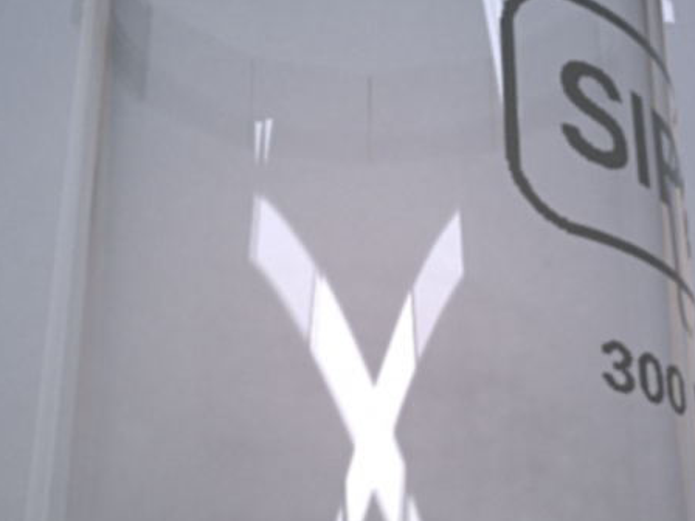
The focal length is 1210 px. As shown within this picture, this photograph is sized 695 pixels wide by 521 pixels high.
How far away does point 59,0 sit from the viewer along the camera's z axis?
20.6 centimetres

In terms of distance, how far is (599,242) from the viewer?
0.110m

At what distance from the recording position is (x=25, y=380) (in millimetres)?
176

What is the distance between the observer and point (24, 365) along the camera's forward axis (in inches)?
6.98

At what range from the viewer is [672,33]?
20.1cm

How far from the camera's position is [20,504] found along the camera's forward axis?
0.168 m

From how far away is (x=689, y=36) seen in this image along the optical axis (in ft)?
0.660

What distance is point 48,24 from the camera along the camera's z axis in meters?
0.204

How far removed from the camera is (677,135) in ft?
0.633
